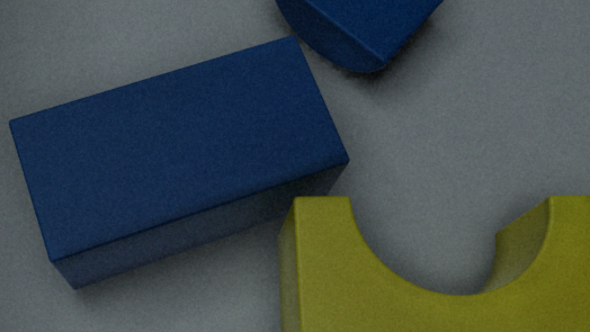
Question: So how far away from us is the yellow block near [572, 315] in this picture?
A: 138 mm
B: 240 mm
C: 79 mm
Answer: A

Question: So how far away from us is pixel [376, 205] in this picture?
A: 105 mm
B: 172 mm
Answer: B

Question: So how far away from us is pixel [354, 60] in this picture?
A: 119 mm
B: 57 mm
C: 173 mm
D: 82 mm
Answer: C

Question: So how far away from us is pixel [238, 293] in this picture?
A: 160 mm
B: 88 mm
Answer: A

Question: So how far away from us is pixel [391, 79] in this picture?
A: 184 mm
B: 265 mm
Answer: A

